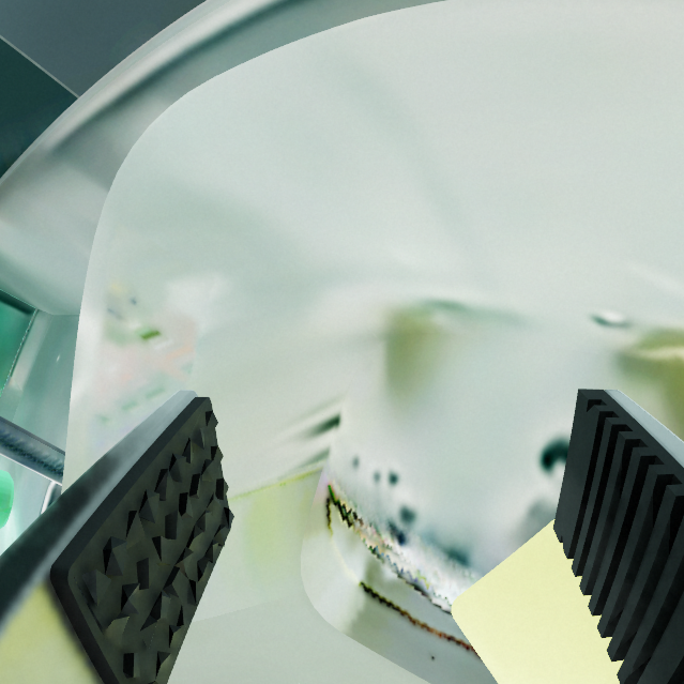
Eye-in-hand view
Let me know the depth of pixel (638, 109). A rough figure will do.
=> 7 cm
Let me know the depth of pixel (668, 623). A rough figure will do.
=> 3 cm
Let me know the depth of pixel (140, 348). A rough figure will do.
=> 13 cm
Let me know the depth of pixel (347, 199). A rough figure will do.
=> 14 cm
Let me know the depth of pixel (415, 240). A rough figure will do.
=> 15 cm
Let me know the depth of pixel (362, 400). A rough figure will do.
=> 20 cm
